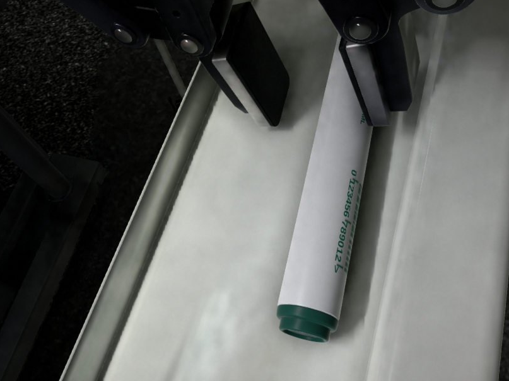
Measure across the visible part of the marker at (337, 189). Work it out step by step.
Real span ≈ 1.7 cm
Edges: (304, 183), (360, 194)
Apparent span = √((360 − 304)² + (194 − 183)²) = 57 px
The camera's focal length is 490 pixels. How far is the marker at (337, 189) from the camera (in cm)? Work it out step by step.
Distance = focal length × real span / apparent span = 490 × 1.7 / 57 = 14.6 cm
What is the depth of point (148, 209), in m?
0.153
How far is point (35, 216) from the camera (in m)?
0.890
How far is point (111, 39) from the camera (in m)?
1.104
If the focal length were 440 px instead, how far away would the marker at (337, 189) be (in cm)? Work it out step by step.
Distance = focal length × real span / apparent span = 440 × 1.7 / 57 = 13.1 cm
